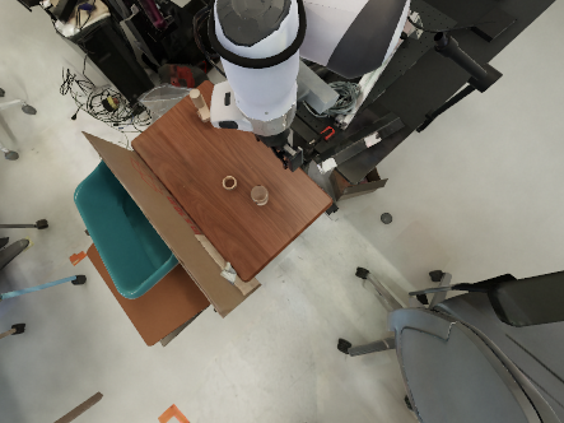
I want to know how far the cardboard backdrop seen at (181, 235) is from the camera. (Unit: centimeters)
59.7 centimeters.
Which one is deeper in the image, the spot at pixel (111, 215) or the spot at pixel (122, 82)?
The spot at pixel (122, 82).
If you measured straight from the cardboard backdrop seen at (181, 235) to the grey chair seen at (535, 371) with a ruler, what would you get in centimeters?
111.0 centimeters.
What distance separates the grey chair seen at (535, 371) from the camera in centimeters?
78.1 centimeters.
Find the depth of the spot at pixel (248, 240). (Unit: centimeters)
67.9 centimeters.
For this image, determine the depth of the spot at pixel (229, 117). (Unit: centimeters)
34.3 centimeters.
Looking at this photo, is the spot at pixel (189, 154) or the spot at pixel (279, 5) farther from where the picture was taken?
The spot at pixel (189, 154).
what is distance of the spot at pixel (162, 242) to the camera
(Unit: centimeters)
81.2 centimeters.
